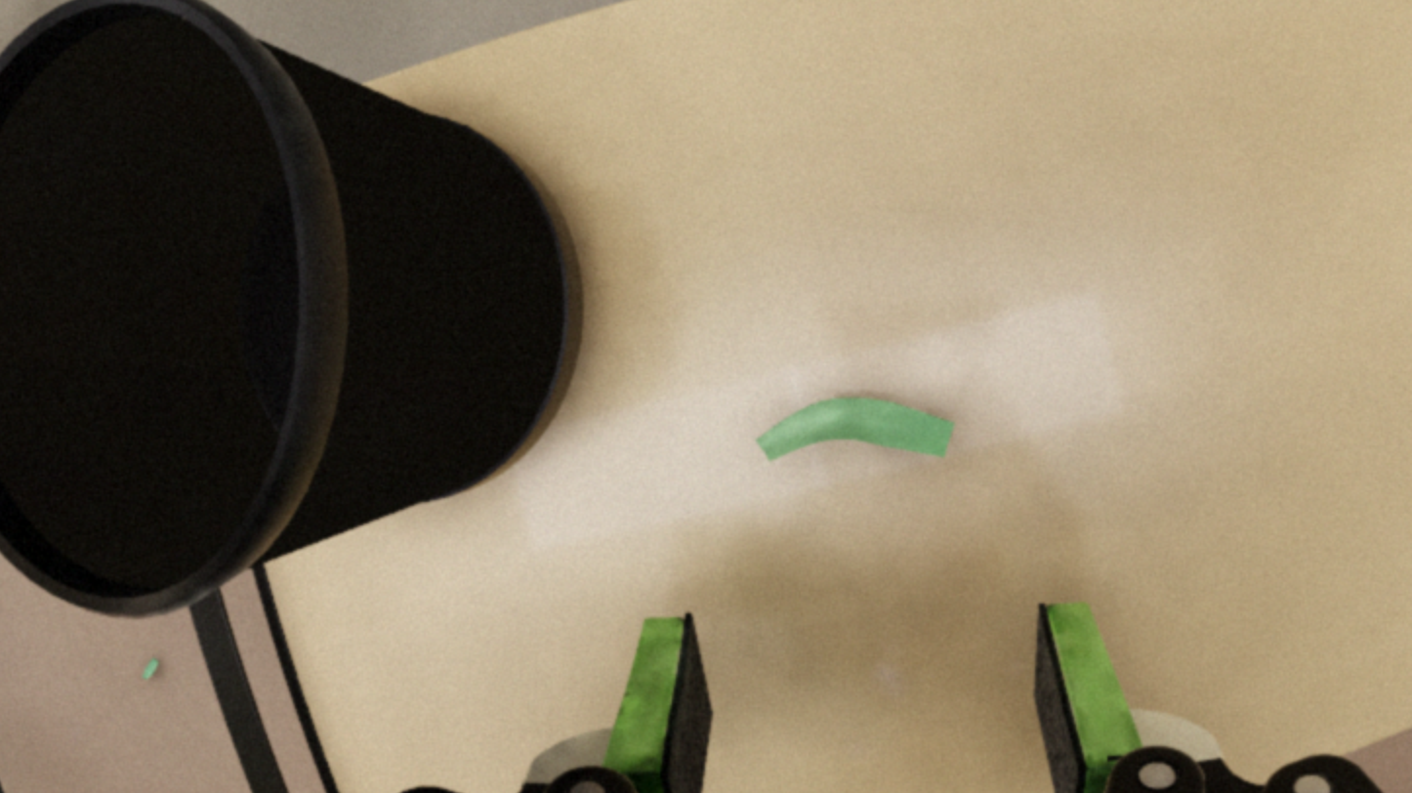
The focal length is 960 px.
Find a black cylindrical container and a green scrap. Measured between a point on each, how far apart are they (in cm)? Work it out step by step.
Black cylindrical container: at (264, 305), depth ≈ 18.0 cm
Green scrap: at (830, 424), depth ≈ 18.3 cm
Offset across the image ≈ 12.4 cm
Depth offset = 18.3 - 18.0 = 0.3 cm
Distance = √(offset across the image² + depth offset²) = √(12.4² + 0.3²) = 12.4 cm
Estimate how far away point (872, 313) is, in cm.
18.6
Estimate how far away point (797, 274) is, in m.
0.19
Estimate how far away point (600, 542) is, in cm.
18.6
